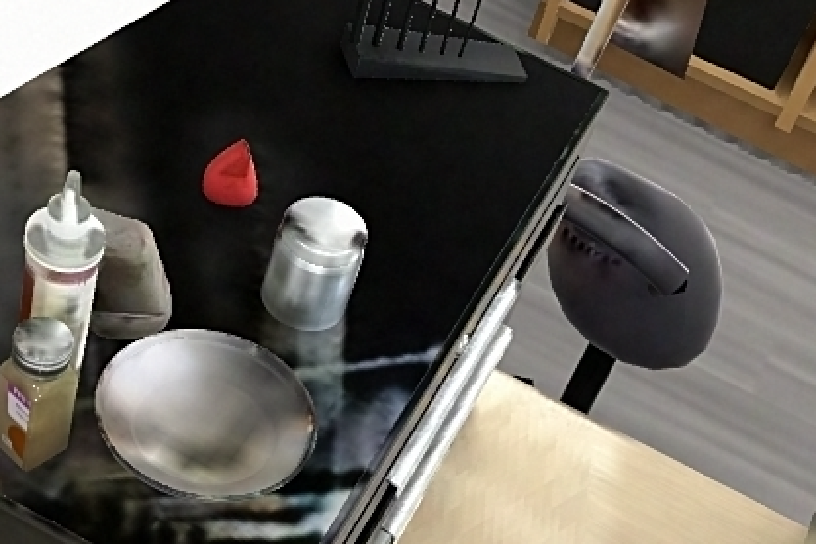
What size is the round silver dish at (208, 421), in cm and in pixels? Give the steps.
Physical size ≈ 13.9 cm
Edges: (95, 415), (317, 415)
Size in the image = 317 - 95 = 222 px
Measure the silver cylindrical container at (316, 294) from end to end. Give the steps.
Physical size ≈ 9.1 cm
Edges: (292, 326), (335, 200)
Size in the image = √((335 - 292)² + (326 - 200)²) = 133 px
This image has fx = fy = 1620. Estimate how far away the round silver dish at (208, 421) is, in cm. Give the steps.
Depth = focal length · physical size / size in the image = 1620 · 13.9 / 222 = 101.4 cm
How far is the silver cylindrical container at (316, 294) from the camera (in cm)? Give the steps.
Depth = focal length · physical size / size in the image = 1620 · 9.1 / 133 = 110.8 cm
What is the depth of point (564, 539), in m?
1.597
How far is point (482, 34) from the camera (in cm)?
140.9
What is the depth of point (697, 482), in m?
1.693
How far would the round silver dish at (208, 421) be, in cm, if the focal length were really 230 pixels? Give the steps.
Depth = focal length · physical size / size in the image = 230 · 13.9 / 222 = 14.4 cm
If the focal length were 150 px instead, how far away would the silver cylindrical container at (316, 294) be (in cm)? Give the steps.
Depth = focal length · physical size / size in the image = 150 · 9.1 / 133 = 10.3 cm
